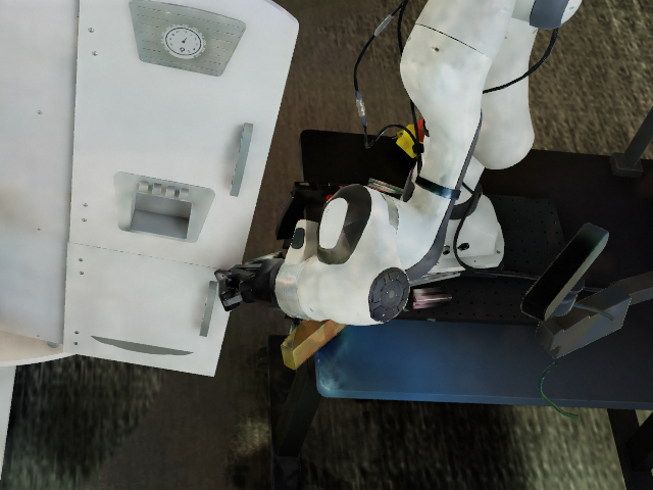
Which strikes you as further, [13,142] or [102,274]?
[102,274]

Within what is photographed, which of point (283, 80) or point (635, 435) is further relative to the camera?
point (635, 435)

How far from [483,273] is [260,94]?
2.507 ft

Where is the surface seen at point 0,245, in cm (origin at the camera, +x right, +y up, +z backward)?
(-48.8, -0.1, -164.1)

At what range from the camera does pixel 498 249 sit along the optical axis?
6.598 ft

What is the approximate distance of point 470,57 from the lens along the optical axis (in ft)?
4.435

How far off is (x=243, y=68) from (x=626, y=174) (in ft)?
3.919

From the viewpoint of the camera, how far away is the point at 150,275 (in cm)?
164.3

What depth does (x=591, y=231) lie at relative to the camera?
1.398m

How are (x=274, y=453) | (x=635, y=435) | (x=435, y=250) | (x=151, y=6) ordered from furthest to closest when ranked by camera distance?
(x=635, y=435), (x=274, y=453), (x=435, y=250), (x=151, y=6)

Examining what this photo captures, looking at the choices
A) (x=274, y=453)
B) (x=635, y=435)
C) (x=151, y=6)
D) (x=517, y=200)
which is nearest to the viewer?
(x=151, y=6)

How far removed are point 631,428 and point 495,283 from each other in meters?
1.028

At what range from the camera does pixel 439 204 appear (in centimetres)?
145.4

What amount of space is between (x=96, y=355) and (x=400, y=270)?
0.675 m

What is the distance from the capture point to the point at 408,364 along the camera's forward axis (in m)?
1.872

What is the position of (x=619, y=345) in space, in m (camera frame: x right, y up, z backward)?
(0.532, -0.182, -1.990)

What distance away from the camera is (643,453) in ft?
8.852

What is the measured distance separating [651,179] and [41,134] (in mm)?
1348

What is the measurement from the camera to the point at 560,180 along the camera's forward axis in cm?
223.1

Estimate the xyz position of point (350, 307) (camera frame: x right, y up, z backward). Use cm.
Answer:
(3.0, -7.8, -136.0)

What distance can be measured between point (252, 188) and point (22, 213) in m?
0.352

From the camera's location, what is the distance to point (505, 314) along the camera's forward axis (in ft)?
6.449

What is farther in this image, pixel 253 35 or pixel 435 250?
pixel 435 250
